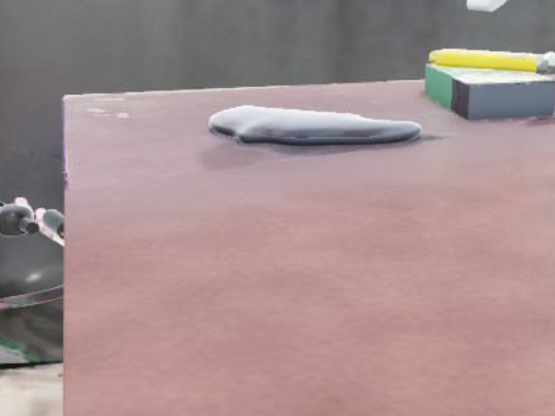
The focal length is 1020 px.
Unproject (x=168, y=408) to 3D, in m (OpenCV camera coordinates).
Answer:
(-0.030, 0.055, 0.285)

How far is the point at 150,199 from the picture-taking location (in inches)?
19.37

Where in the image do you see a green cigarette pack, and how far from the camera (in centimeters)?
[508,102], 66.1 centimeters

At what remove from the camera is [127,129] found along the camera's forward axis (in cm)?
65.0

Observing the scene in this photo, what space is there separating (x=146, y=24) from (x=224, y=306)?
2.012 meters

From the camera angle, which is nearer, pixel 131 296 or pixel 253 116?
pixel 131 296

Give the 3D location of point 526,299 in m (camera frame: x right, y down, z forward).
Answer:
(0.088, 0.032, 0.356)

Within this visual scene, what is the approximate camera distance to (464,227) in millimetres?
439

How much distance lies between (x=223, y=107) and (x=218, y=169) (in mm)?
179

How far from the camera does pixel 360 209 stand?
46.8cm

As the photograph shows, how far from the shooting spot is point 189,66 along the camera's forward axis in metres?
2.369

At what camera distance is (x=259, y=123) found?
613 millimetres

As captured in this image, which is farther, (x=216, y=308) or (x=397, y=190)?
(x=397, y=190)

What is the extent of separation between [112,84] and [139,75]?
0.065m

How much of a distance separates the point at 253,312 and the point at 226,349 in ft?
0.102

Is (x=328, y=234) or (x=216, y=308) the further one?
(x=328, y=234)

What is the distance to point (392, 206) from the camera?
1.551ft

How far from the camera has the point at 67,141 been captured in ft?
2.031
